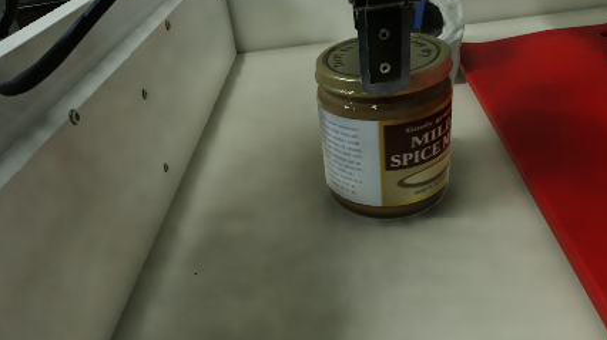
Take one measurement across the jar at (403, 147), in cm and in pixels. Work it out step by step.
Physical size ≈ 6.9 cm
Edges: (323, 155), (449, 144)
Apparent size = √((449 − 323)² + (155 − 144)²) = 126 px
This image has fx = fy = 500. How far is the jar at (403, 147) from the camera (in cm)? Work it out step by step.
Depth = focal length × physical size / apparent size = 500 × 6.9 / 126 = 27.4 cm
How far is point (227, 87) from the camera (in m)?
0.509
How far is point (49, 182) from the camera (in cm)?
21.0
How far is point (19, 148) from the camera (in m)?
0.209
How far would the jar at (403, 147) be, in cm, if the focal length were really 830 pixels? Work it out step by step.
Depth = focal length × physical size / apparent size = 830 × 6.9 / 126 = 45.5 cm
